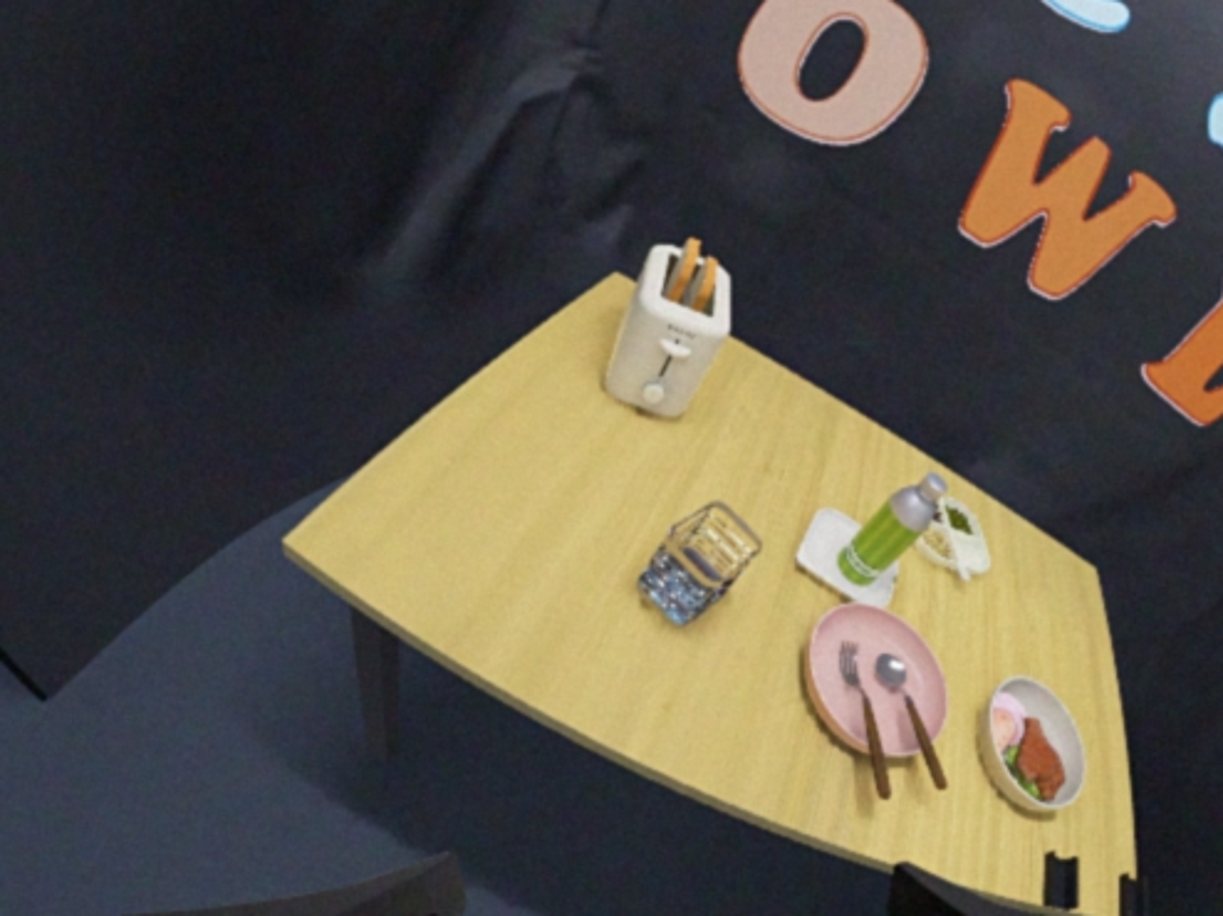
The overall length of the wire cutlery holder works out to 5.3 in.
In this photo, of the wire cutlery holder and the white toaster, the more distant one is the white toaster.
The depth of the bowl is 30.4 in.
